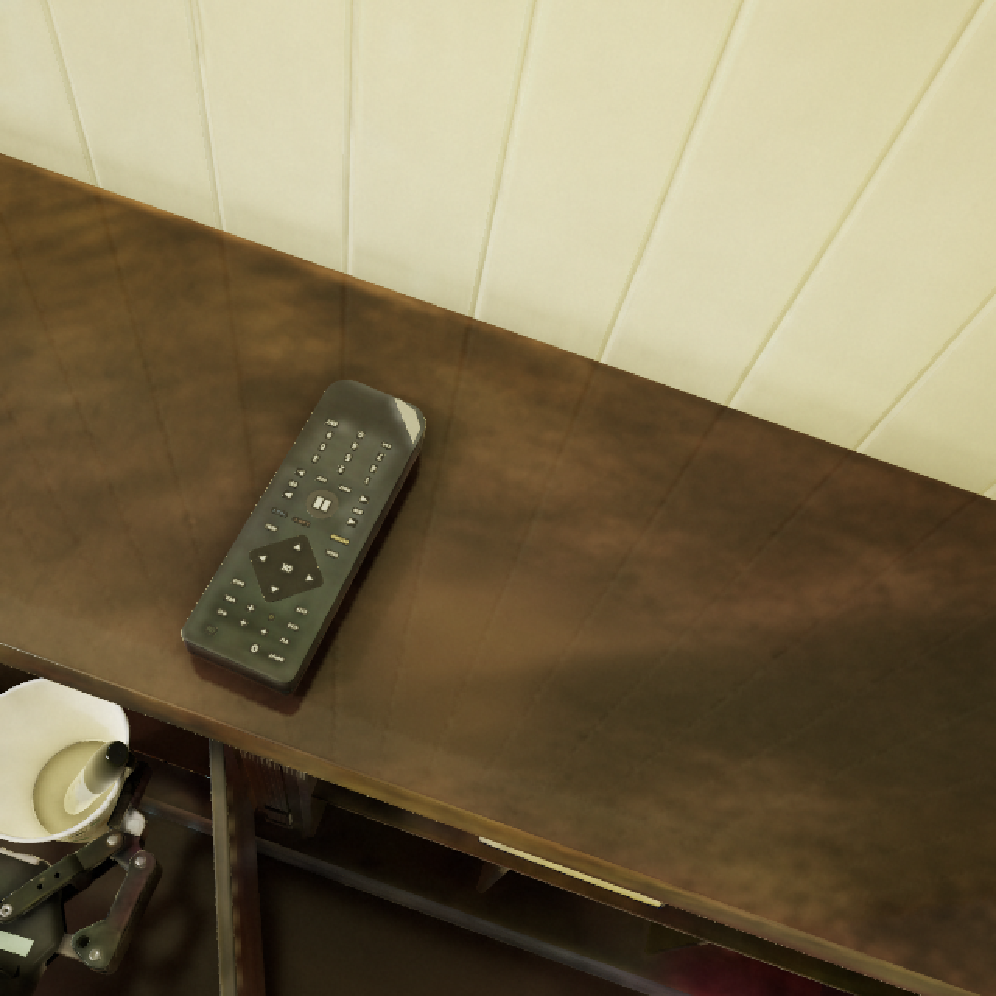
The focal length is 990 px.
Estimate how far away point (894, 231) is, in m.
0.468
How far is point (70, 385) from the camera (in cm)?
51.6
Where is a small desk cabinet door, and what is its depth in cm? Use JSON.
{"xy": [235, 847], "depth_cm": 48.4}
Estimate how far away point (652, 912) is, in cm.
54.9
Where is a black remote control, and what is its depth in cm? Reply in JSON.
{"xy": [271, 599], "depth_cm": 44.9}
